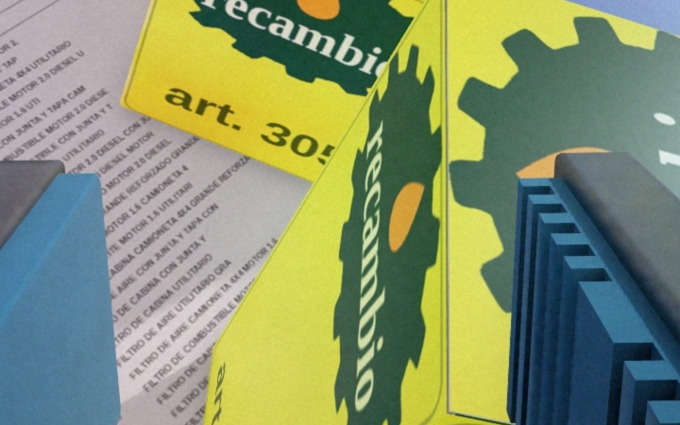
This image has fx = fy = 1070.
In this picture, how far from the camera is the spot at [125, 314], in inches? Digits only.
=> 10.6
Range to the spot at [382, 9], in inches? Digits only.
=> 10.0
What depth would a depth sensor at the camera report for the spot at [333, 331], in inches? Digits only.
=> 6.8
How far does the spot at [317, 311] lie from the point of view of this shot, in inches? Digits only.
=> 7.3
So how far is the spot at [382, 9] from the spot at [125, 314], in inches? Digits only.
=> 3.9
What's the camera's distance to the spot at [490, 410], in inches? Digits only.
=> 4.8
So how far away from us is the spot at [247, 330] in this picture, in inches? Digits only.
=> 9.3
